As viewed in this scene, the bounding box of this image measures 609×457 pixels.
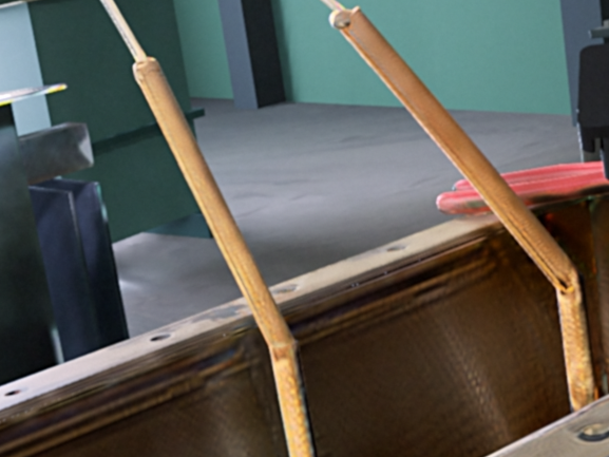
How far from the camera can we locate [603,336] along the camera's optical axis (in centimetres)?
99.2

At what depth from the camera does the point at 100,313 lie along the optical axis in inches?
80.18

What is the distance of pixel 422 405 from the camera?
0.893 meters

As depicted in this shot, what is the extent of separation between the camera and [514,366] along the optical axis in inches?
37.06

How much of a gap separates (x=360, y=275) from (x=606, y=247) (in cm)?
20.8

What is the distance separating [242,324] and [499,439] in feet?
0.766

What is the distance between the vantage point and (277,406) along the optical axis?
82.2cm

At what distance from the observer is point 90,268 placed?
6.637ft

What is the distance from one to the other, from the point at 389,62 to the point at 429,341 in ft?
0.585

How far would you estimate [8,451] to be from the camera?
718 mm

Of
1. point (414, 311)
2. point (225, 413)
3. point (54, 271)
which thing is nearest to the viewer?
point (225, 413)

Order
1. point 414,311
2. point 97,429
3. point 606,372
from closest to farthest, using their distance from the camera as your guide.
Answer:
point 97,429, point 414,311, point 606,372

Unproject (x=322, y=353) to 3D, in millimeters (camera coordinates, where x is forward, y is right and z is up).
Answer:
(838, 11, -74)

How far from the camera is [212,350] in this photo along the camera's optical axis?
0.789 meters

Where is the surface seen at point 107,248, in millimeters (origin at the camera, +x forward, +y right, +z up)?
(1975, -279, -28)

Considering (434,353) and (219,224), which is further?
(434,353)

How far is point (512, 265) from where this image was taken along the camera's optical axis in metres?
0.929

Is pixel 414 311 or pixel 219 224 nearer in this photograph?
pixel 219 224

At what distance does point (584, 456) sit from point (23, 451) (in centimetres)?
32.6

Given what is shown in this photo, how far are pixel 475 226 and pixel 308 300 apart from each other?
149mm

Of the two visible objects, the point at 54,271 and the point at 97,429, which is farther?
the point at 54,271

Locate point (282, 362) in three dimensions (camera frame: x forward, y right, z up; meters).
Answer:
(0.781, -0.012, -0.075)

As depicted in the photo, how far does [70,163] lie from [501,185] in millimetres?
1103
